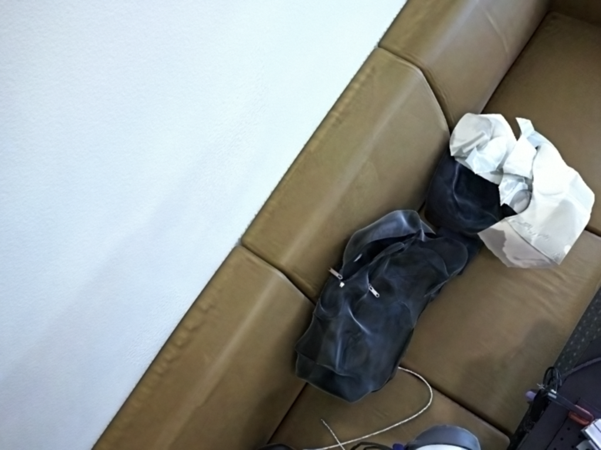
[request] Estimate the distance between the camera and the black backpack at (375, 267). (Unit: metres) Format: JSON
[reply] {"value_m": 1.62}
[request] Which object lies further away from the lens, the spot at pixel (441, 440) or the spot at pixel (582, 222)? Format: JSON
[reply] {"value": "spot at pixel (582, 222)"}
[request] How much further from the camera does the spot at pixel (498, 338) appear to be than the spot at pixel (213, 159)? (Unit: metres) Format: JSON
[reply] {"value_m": 0.53}
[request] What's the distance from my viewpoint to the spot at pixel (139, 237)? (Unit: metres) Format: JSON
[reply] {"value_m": 1.14}
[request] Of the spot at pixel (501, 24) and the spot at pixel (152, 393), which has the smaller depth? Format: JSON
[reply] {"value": "spot at pixel (152, 393)"}
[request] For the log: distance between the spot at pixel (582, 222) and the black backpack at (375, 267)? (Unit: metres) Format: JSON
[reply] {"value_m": 0.50}
